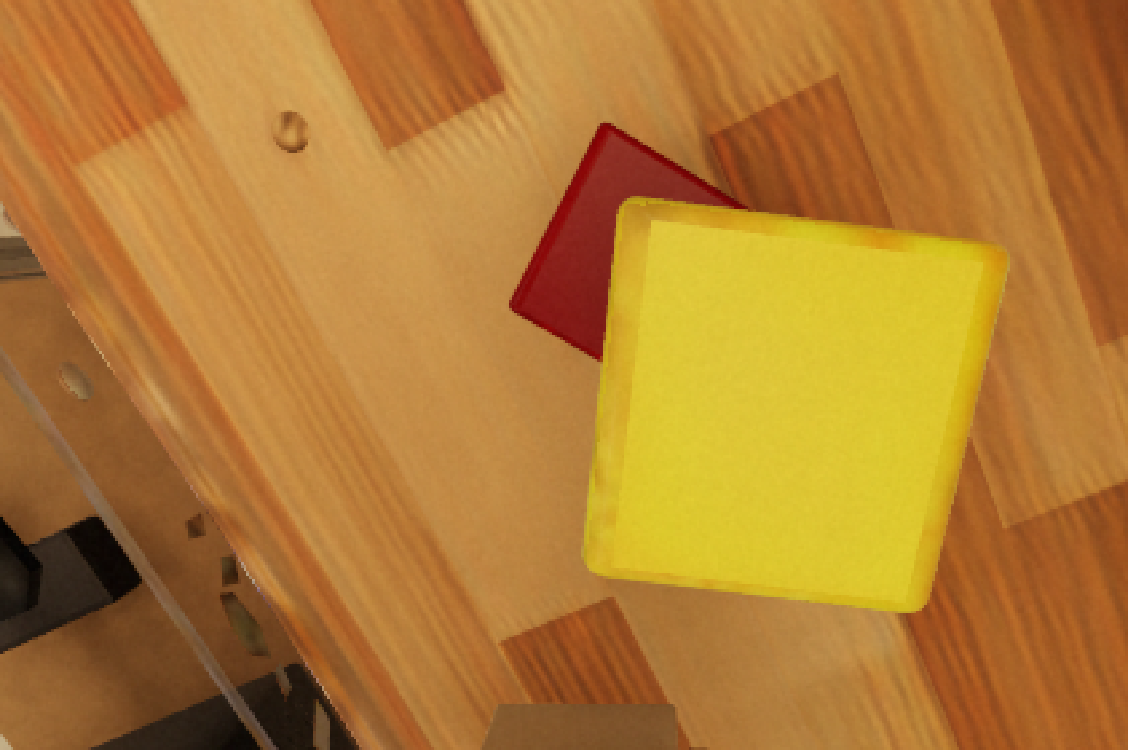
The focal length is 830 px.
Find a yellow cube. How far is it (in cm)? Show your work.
Pixel: (781, 384)
Endpoints: (768, 596), (815, 220)
Size in pixels = sqrt((815 - 768)^2 + (596 - 220)^2) = 379 px
Actual size ≈ 2.9 cm
Distance = focal length * actual size / size in pixels = 830 * 2.9 / 379 = 6.4 cm
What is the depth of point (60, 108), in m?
0.169
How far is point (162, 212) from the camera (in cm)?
17.4
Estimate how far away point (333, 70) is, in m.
0.165
